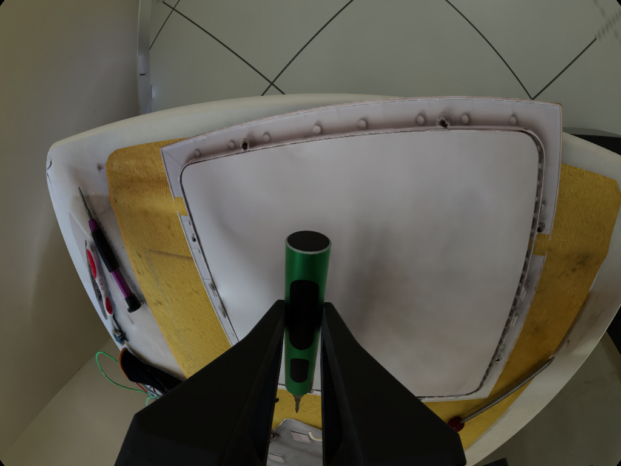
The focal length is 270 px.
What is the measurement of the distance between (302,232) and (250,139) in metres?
0.058

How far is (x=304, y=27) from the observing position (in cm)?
65.9

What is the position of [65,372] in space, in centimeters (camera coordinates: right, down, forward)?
(-91.0, 51.9, 58.0)

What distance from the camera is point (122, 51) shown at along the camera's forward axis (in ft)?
2.232

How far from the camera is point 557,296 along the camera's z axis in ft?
0.362

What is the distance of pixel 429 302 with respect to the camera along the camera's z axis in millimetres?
132

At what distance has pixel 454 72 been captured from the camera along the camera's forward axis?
23.82 inches

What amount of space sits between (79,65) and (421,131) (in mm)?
1083

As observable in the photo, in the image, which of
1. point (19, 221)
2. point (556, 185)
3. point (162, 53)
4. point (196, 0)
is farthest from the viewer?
point (162, 53)

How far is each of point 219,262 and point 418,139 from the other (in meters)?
0.131

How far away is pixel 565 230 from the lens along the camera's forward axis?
9.5cm

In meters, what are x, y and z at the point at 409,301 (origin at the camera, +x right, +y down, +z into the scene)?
(0.054, 0.037, 0.134)

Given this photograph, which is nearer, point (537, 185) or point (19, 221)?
point (537, 185)

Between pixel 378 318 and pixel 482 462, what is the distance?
0.727m

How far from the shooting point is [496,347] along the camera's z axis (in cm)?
13.3

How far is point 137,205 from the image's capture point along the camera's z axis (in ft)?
0.539

